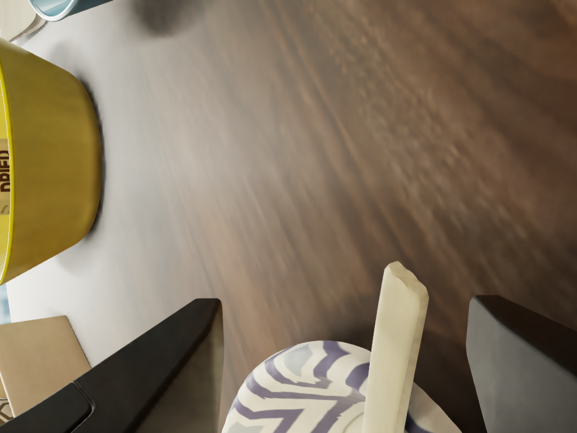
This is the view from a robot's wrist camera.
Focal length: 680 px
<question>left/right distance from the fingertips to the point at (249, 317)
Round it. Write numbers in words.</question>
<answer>Left: three centimetres</answer>
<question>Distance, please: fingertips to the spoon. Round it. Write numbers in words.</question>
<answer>Four centimetres</answer>
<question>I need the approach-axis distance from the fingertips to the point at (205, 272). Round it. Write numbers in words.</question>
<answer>Twenty-two centimetres</answer>
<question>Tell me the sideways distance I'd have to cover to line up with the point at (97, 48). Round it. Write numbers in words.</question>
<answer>Left: fourteen centimetres</answer>
